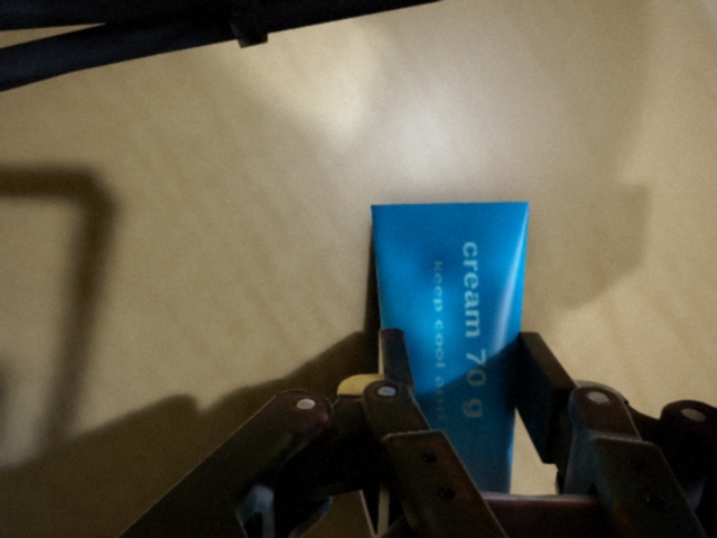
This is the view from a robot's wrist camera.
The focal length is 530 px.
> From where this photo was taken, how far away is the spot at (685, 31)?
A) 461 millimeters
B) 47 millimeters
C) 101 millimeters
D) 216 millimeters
D
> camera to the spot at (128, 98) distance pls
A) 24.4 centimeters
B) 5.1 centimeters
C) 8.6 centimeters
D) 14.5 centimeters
D
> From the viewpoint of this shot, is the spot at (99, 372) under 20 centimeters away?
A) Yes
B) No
A
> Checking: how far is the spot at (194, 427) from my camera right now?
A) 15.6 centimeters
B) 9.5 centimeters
A
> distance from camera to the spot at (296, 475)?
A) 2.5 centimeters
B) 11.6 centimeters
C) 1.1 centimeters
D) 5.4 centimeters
B
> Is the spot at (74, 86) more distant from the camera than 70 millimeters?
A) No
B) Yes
B
